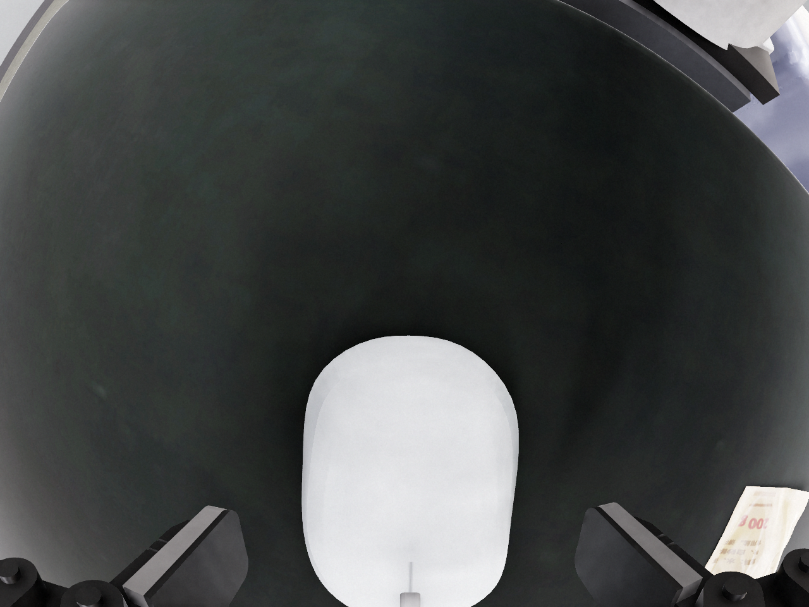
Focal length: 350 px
finger alignment to the spot at <686, 98> ... 13.4 centimeters to the right / 15.9 centimeters up
Euclidean distance to the spot at <47, 147> from fingertips ... 25.1 centimeters
the spot at <686, 98> along-axis distance ahead of gripper ... 3.1 centimeters
lateral correction for the spot at <47, 428> ... left
